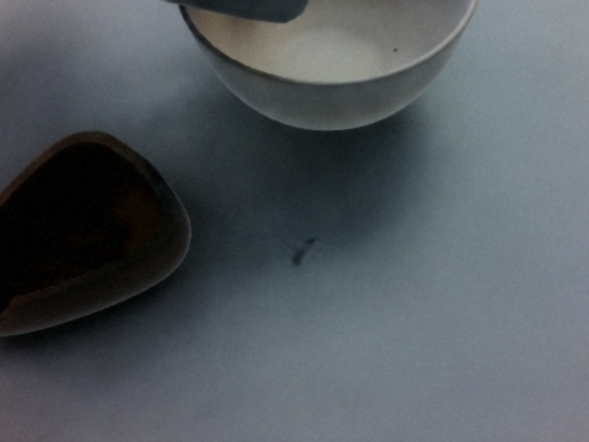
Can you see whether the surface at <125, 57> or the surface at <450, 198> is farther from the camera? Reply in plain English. Measured from the camera, the farther of the surface at <125, 57> and the surface at <450, 198> is the surface at <125, 57>.
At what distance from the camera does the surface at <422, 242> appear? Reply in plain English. The range from the camera to the surface at <422, 242> is 34.9 centimeters.
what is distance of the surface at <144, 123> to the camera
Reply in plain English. From the lens, the surface at <144, 123> is about 39.4 centimeters away.
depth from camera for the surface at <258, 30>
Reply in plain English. The distance between the lens and the surface at <258, 30> is 38.5 centimeters.
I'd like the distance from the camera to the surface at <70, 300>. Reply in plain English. The range from the camera to the surface at <70, 300> is 31.9 centimeters.
